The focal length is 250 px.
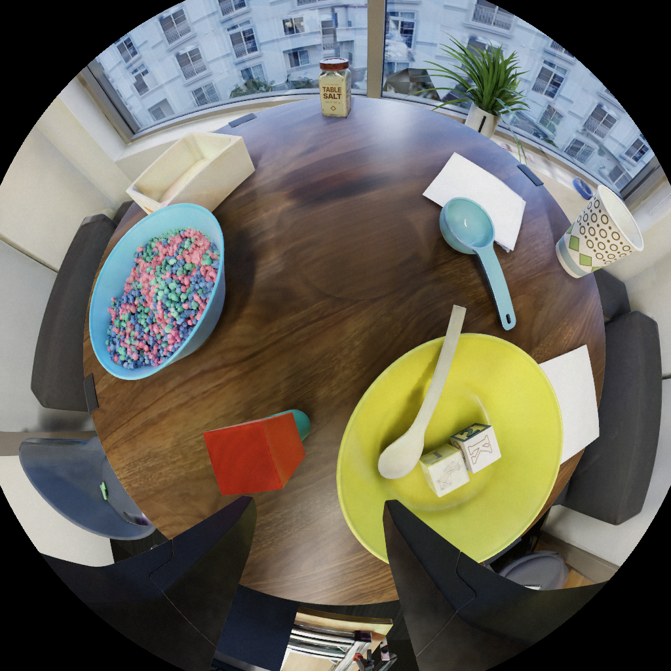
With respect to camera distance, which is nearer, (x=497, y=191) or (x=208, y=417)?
(x=208, y=417)

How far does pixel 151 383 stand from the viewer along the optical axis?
220 mm

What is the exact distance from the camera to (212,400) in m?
0.213

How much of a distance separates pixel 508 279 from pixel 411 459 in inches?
8.37

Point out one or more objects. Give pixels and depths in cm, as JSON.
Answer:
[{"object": "white block", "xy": [442, 464], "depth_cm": 16.1}, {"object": "wooden box", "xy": [187, 173], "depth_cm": 28.9}, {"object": "blue bowl", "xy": [115, 272], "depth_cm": 20.0}, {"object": "white spoon", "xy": [413, 441], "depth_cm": 18.0}]

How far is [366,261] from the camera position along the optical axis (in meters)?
0.239

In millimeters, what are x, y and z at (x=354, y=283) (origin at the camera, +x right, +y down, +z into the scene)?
(18, -49, 234)

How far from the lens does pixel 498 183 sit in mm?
240

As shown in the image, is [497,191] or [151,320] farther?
[497,191]

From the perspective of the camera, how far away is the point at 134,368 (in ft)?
0.575

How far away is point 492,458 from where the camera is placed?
0.158 meters

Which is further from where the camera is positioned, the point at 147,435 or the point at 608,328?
the point at 608,328

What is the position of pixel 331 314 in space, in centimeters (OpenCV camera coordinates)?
(-0.4, -1.9, 22.8)

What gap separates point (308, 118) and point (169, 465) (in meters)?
0.527

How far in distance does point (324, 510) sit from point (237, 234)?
0.964 ft

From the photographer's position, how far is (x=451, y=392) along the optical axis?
0.662 feet

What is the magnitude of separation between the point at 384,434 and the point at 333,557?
134mm

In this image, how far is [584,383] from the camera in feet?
0.628
